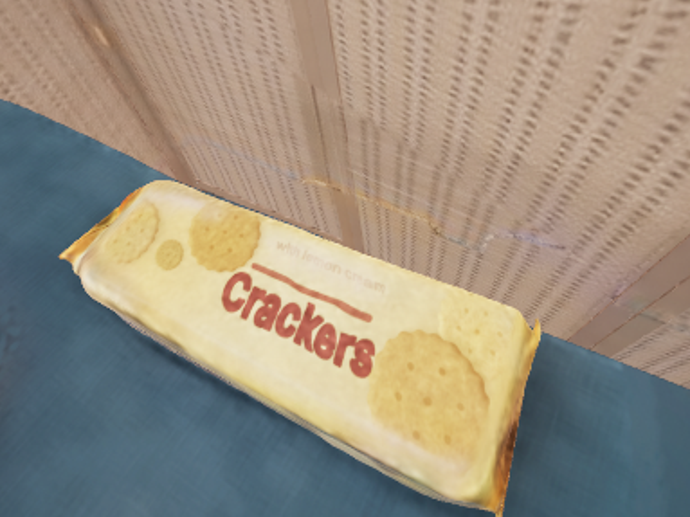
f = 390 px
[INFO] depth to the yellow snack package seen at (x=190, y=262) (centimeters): 14.7
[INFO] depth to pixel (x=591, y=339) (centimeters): 58.8
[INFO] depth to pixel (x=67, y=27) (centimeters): 71.5
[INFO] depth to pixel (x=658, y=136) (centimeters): 34.5
